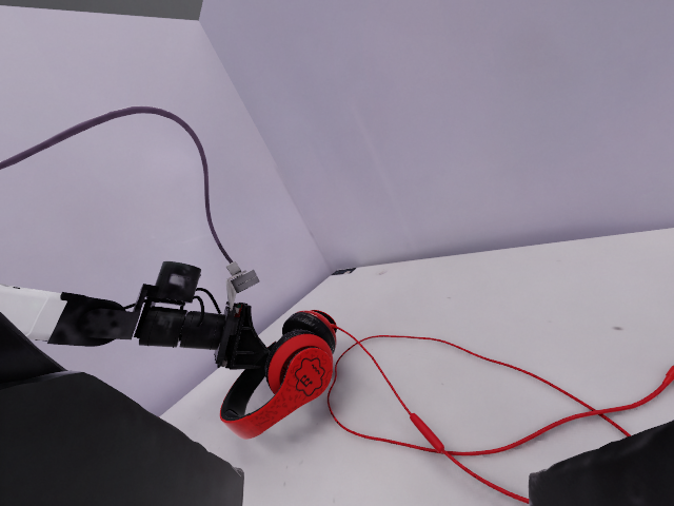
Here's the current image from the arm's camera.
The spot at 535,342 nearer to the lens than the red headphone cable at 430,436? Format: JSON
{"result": false}
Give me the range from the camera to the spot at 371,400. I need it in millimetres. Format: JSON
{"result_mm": 330}
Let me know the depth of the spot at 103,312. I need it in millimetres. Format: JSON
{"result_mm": 313}
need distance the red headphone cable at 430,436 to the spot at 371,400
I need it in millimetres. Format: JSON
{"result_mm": 116}
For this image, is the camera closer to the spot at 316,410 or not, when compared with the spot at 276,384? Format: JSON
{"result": false}
